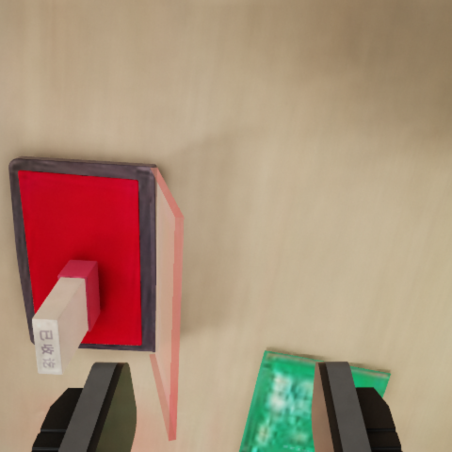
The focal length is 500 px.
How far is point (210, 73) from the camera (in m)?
0.277
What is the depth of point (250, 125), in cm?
28.8
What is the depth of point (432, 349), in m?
0.345
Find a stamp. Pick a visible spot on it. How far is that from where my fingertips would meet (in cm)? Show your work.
Where the fingertips would meet: at (222, 407), depth ≈ 11.1 cm
Stamp: at (52, 328), depth ≈ 25.3 cm
Ahead = object depth − fingertip depth = 25.3 − 11.1 = 14.2 cm
Right of the fingertips ≈ -9.3 cm
Down from the fingertips ≈ 1.1 cm
Straight-line distance = √(ahead² + right² + down²) = √(14.2² + (-9.3)² + 1.1²) = 17.0 cm
